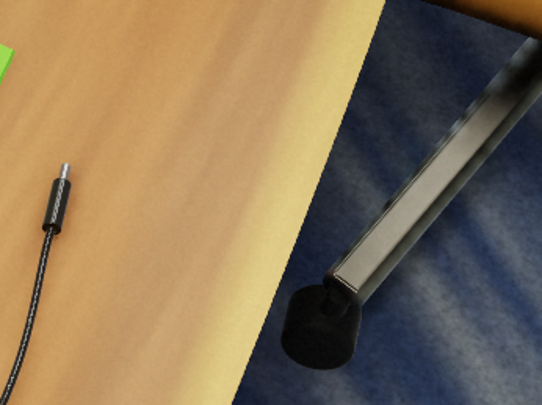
The actual distance between the spot at (151, 11) and the black cable @ (60, 199) is close to 14 centimetres.
From where the picture was taken, the spot at (39, 144) is about 164 centimetres away.
Along the camera's viewing axis, the black cable @ (60, 199) is 162 centimetres out.
The z-distance from the camera to the spot at (406, 279) is 257 centimetres.
In camera coordinates, the spot at (289, 202) has a depth of 167 centimetres.
In camera coordinates, the spot at (398, 224) has a depth of 247 centimetres.
Depth-wise, of the spot at (151, 11) and the spot at (328, 186), the nearer is the spot at (151, 11).
